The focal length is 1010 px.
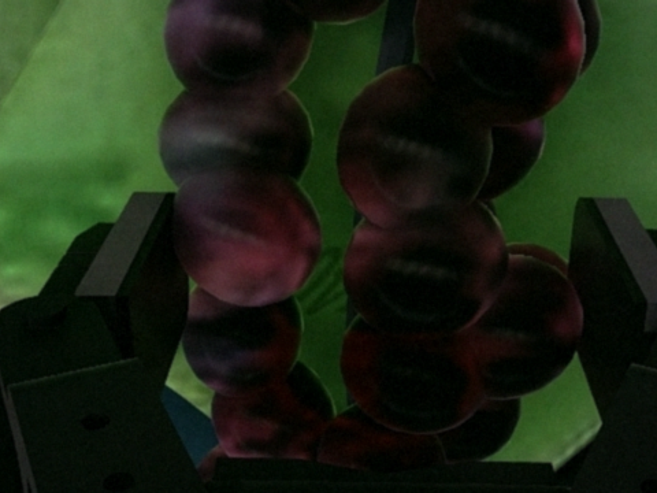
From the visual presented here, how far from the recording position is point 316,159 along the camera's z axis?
0.175 meters

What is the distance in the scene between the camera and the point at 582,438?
0.663ft

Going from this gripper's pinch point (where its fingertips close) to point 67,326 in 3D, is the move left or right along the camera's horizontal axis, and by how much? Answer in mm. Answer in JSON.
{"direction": "left", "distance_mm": 37}

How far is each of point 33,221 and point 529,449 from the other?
0.344 feet

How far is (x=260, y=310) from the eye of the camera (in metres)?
0.162

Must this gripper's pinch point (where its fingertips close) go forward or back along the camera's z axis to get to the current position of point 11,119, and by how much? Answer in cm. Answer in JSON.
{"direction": "forward", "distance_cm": 2.0}

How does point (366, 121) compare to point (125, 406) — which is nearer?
point (125, 406)

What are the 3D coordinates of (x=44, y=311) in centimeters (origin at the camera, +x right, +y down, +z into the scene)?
(-3.1, 0.7, 11.3)

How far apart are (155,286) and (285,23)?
41 millimetres

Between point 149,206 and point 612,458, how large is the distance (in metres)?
0.085

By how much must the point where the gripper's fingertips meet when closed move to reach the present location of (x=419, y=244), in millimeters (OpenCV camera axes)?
(4, -2, -25)

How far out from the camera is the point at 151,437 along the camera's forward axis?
3.34 inches

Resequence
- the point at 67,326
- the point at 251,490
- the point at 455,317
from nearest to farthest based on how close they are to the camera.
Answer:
the point at 251,490 < the point at 67,326 < the point at 455,317

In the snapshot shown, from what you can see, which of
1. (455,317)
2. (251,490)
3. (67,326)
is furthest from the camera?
(455,317)

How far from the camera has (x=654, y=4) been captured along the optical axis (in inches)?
6.37

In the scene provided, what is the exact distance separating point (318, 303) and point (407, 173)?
0.065 meters

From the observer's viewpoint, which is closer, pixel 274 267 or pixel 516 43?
pixel 516 43

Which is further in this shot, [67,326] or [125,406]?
[67,326]

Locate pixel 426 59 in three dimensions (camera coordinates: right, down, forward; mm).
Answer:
(12, -23, 125)

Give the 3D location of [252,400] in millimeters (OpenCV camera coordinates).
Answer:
(-13, 26, 168)

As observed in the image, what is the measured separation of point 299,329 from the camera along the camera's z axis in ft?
0.550

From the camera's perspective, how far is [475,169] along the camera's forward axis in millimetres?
128

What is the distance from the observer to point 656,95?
0.551ft

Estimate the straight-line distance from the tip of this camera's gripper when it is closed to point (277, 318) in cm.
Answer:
2.0

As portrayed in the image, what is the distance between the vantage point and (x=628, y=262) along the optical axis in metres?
0.129

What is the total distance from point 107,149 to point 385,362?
6.7 centimetres
